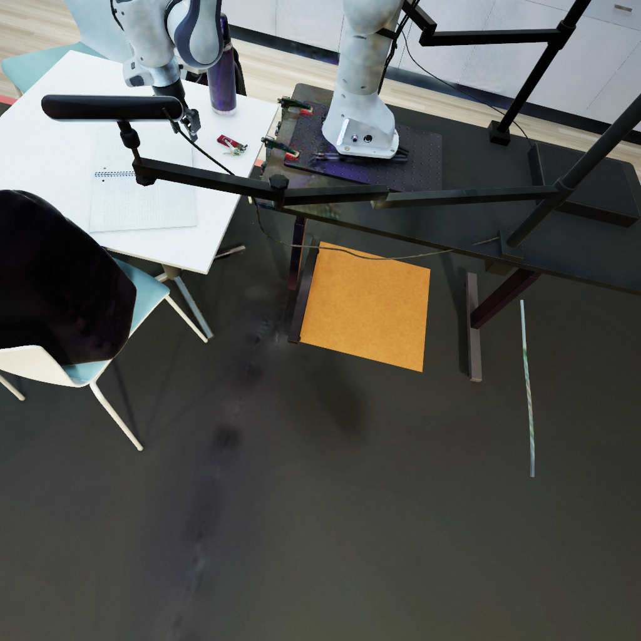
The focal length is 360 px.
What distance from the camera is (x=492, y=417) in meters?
1.627

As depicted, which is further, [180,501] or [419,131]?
[180,501]

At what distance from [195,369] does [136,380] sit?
238 mm

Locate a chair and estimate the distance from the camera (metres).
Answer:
[16,358], 0.764 metres

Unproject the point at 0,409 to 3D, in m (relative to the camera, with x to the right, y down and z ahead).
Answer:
(-1.226, 0.342, 1.380)

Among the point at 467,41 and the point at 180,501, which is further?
the point at 180,501

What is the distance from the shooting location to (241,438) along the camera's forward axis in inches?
56.91

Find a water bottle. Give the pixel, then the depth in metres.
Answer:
[220,77], 1.109 metres

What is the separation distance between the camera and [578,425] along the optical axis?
1664 millimetres

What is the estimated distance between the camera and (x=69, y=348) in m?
0.940

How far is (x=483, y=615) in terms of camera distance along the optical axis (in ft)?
4.191

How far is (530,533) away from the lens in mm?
1423

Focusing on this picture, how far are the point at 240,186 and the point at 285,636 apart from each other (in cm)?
138.8

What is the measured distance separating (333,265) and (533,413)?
1187 millimetres

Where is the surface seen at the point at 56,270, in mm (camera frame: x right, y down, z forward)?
(-581, -111, 790)

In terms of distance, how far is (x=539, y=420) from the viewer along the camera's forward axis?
1.650 m

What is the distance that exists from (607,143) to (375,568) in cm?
142.3

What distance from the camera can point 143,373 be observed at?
1.514m

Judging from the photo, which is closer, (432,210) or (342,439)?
(432,210)
